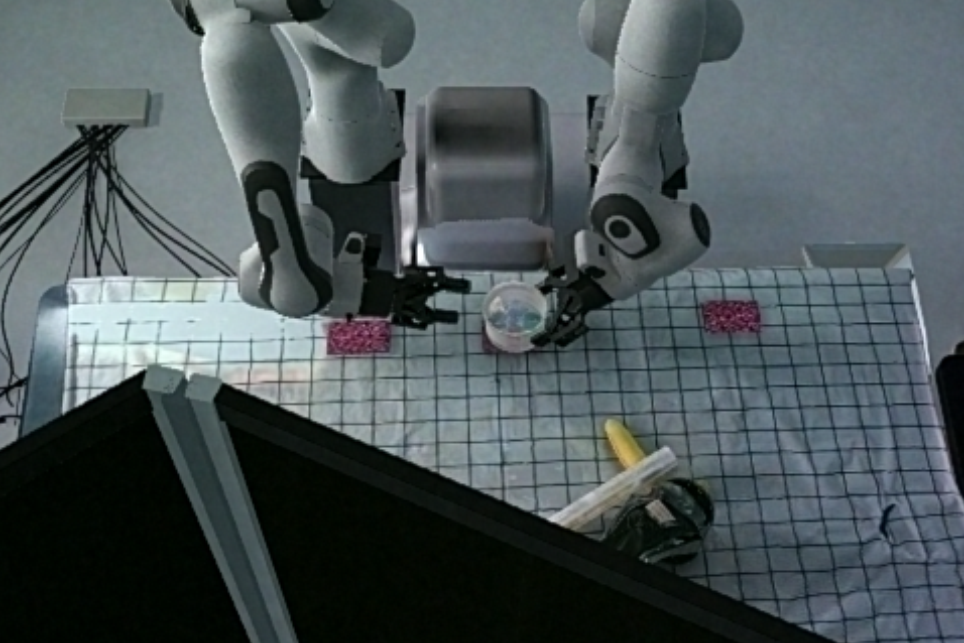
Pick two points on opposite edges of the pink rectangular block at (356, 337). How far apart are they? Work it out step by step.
Physical size ≈ 10.0 cm
Edges: (326, 337), (390, 337)
Size in pixels = 390 − 326 = 64 px
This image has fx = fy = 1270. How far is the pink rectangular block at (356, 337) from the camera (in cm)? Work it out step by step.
Distance = focal length × physical size / size in pixels = 1270 × 10.0 / 64 = 198.4 cm
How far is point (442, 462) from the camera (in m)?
1.911
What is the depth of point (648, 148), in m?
1.872
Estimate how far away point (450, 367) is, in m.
2.002
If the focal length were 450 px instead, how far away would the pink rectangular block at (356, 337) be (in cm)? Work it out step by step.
Distance = focal length × physical size / size in pixels = 450 × 10.0 / 64 = 70.3 cm
